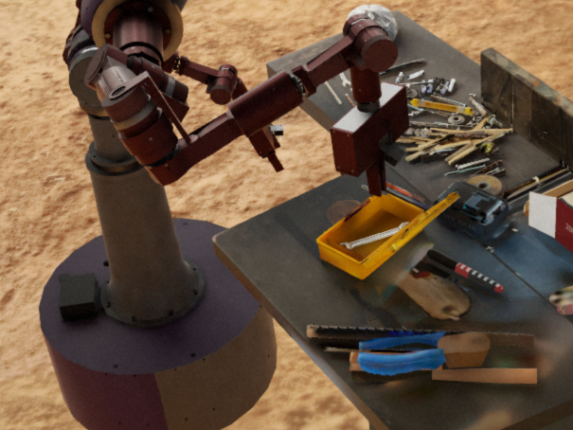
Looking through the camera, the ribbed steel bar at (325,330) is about 2.0 m away.
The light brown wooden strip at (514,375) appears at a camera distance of 1.9 m.
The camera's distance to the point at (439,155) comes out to 2.3 m.
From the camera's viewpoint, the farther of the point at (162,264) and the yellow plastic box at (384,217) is the point at (162,264).
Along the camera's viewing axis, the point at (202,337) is 2.9 m out.
